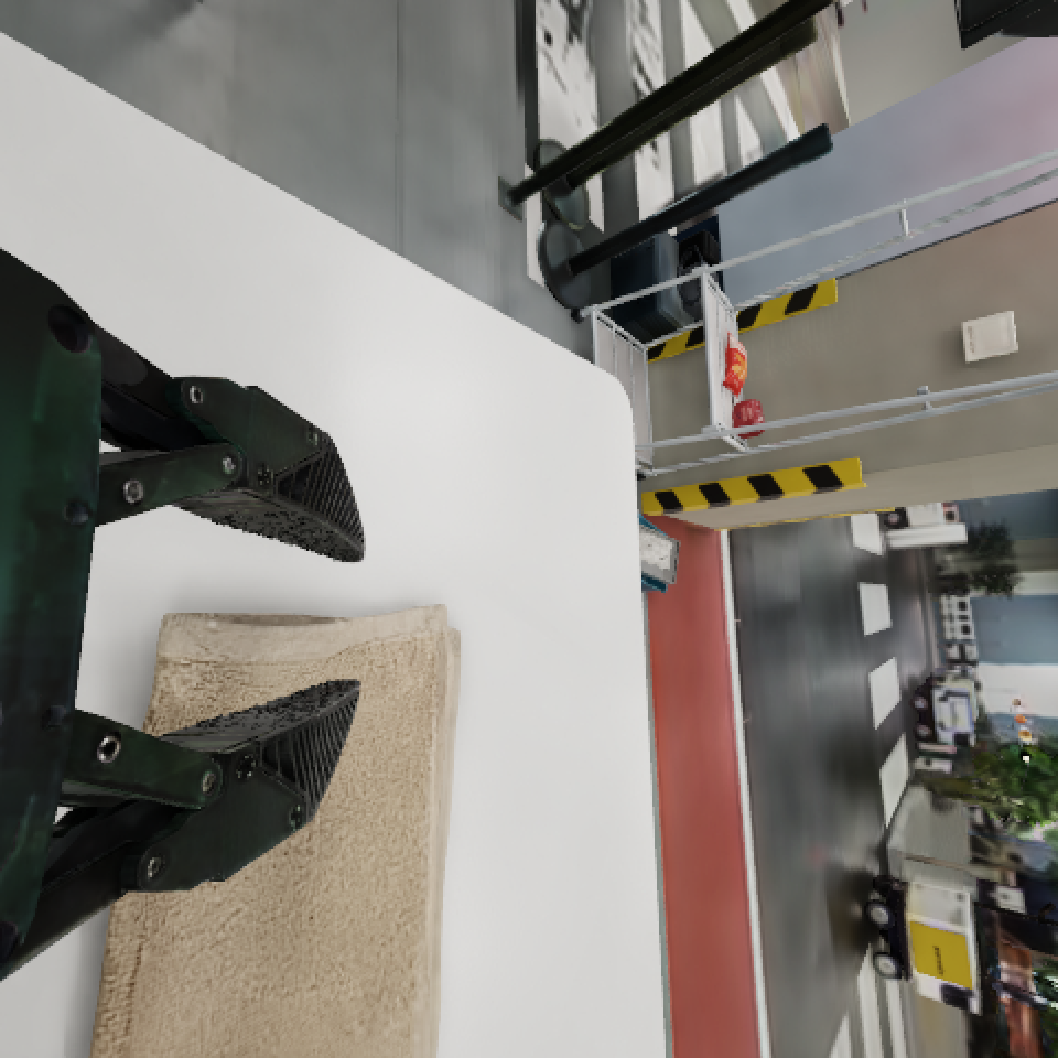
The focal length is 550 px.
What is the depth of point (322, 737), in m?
0.151
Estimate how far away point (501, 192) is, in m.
1.740
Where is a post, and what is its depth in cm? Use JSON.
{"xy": [560, 274], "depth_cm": 191.5}
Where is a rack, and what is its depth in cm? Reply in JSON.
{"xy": [717, 314], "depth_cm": 182.6}
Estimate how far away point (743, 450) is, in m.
1.912
